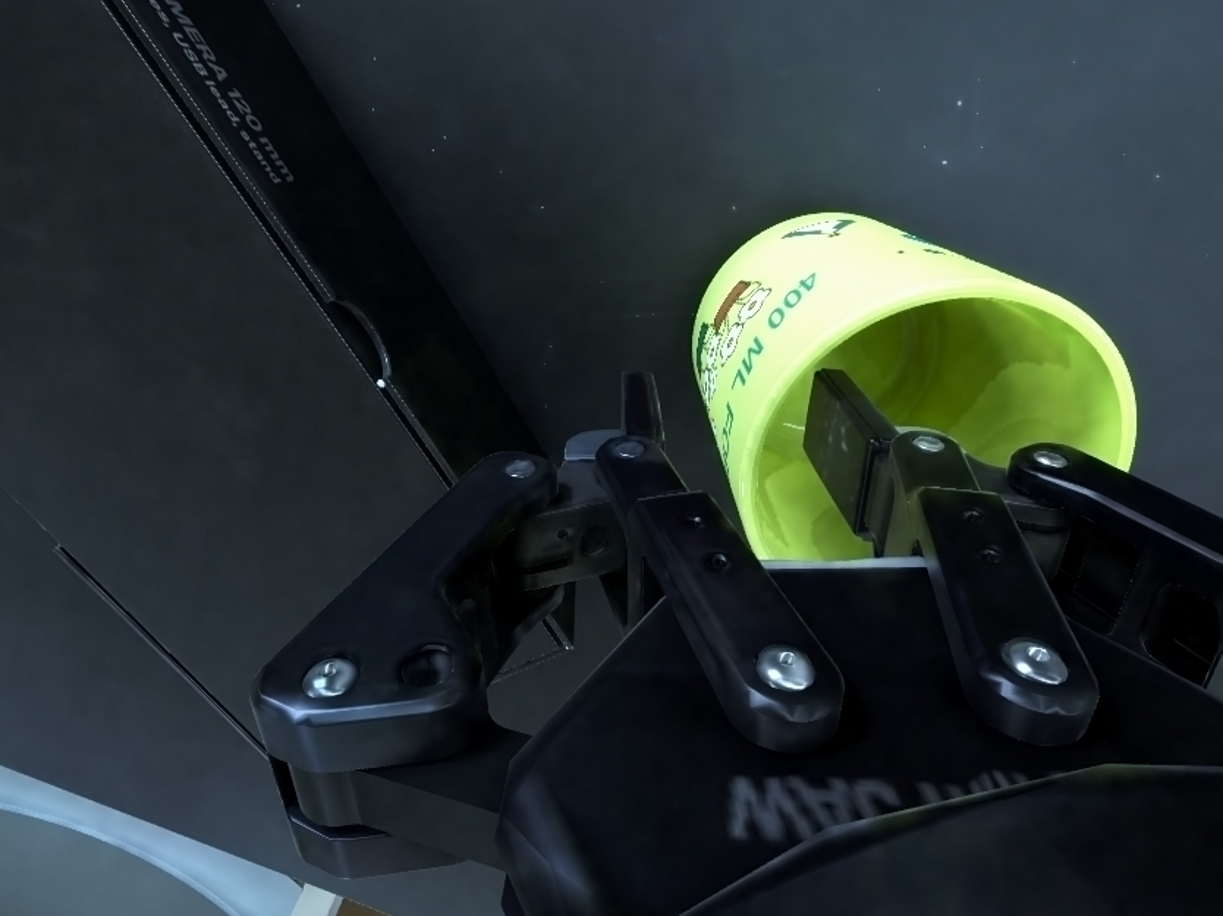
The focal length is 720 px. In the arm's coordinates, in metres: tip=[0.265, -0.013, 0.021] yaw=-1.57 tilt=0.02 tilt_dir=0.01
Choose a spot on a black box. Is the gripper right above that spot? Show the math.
Black box: pixel (232, 49)
Where the gripper would land: (690, 319)
Gap right in the image ≈ -0.113 m
Gap up in the image ≈ 0.077 m
Image right, in the arm's axes = (cos(yaw), sin(yaw)) = (cos(-1.57), sin(-1.57)) = (0.001, -1.000)
Image up, in the arm's axes = (-sin(yaw), cos(yaw)) = (1.000, 0.001)
Move = gap right * image right + gap up * image up = -0.113 * (0.001, -1.000) + 0.077 * (1.000, 0.001) = (0.077, 0.113) m
Goal = tip + move = (0.265, -0.013) + (0.077, 0.113) = (0.342, 0.100) m
Length of the move = sqrt(0.077^2 + 0.113^2) = 0.137 m
Lined up (within 0.02 m)? 0.137 >= 0.02, so no
